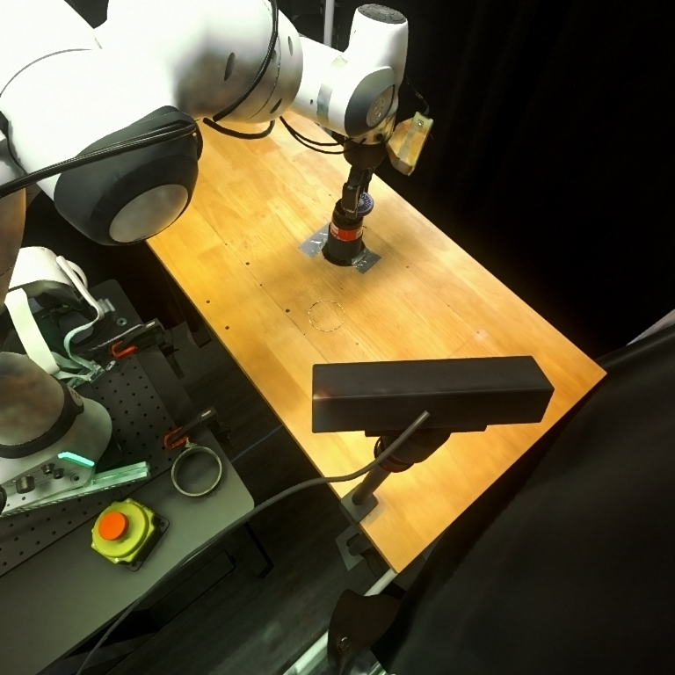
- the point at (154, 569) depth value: 706 mm.
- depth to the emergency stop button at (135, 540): 668 mm.
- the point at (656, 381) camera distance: 745 mm.
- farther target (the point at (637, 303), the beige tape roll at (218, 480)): The point at (637, 303).
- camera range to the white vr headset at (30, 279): 718 mm.
